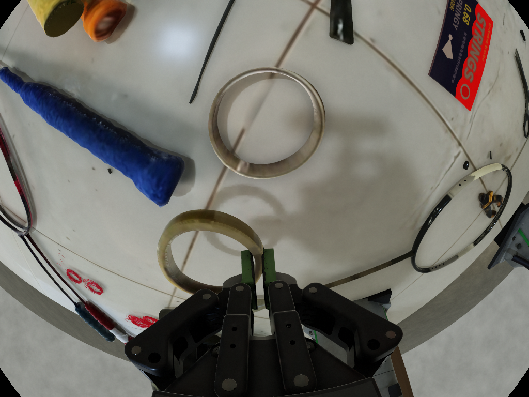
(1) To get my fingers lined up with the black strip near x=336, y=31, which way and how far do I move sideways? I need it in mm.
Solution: 59 millimetres to the right.
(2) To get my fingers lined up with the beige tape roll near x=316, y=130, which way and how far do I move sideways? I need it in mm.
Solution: 46 millimetres to the right.
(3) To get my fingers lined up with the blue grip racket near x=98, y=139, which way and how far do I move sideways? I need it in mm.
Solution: 130 millimetres to the left.
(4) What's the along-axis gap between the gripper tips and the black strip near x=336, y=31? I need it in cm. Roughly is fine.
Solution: 2 centimetres.
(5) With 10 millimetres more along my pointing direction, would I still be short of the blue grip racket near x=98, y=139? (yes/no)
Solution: Yes.
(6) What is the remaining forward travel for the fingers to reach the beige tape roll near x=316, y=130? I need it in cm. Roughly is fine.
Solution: 3 centimetres.
